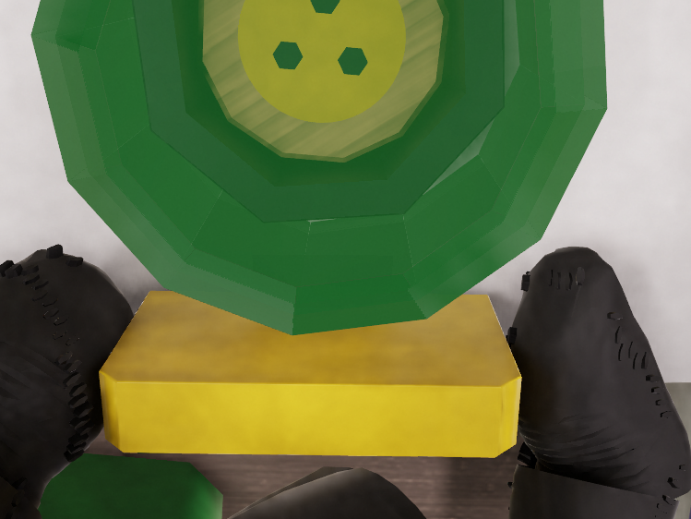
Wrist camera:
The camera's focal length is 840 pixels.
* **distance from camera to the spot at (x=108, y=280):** 5 in
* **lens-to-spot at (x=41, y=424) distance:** 4 in
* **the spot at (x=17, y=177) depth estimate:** 5 in
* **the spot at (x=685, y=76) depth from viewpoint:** 5 in
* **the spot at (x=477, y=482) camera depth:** 9 in
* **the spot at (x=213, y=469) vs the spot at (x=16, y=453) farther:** the spot at (x=213, y=469)
